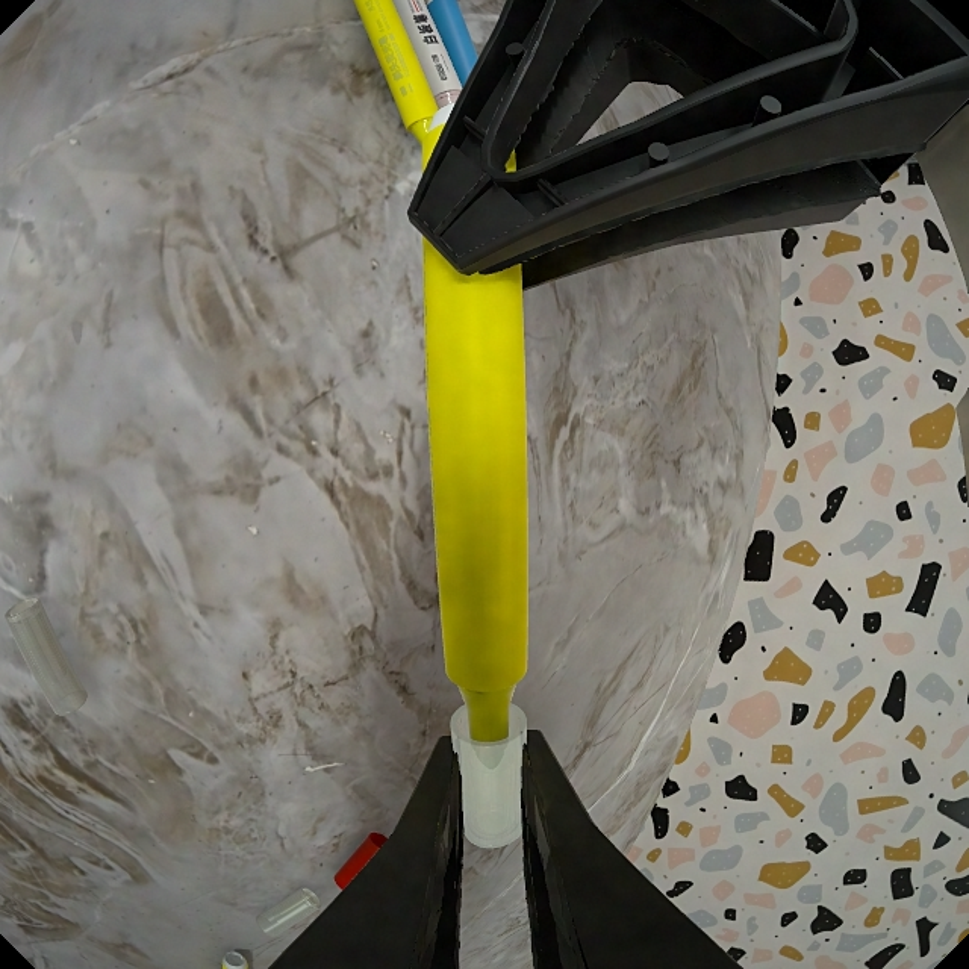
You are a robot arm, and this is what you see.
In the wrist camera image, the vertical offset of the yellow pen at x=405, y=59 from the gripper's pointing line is 19.9 centimetres up.
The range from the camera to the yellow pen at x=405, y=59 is 12.2 centimetres.
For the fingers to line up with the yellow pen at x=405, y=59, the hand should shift 3.0 centimetres left.
